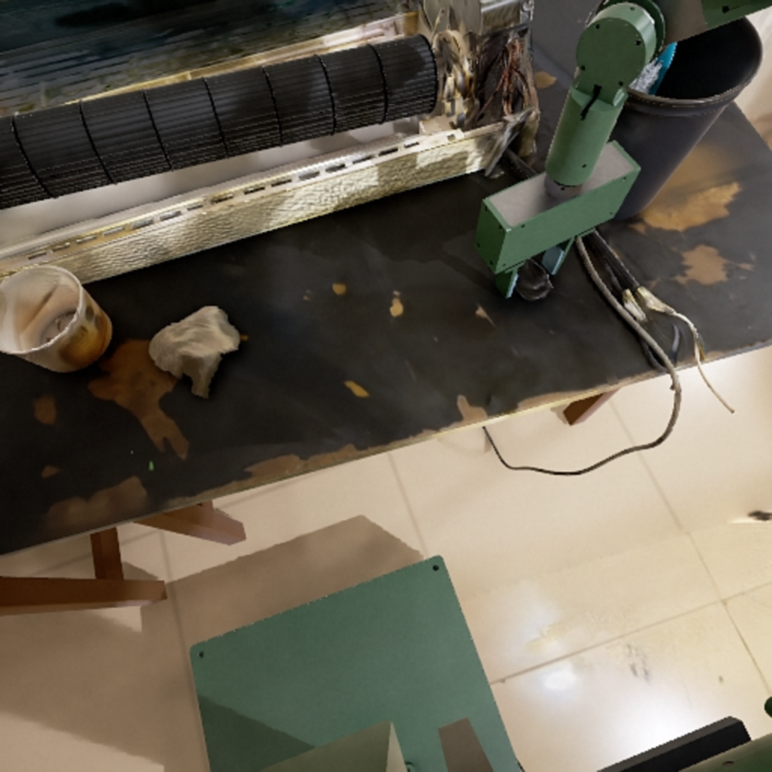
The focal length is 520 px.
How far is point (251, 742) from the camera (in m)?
0.915
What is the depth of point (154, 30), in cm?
81.0
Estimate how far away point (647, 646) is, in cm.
116.2
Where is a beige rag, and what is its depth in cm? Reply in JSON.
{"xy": [180, 346], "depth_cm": 60.9}
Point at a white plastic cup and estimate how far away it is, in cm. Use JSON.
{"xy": [21, 330], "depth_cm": 61.9}
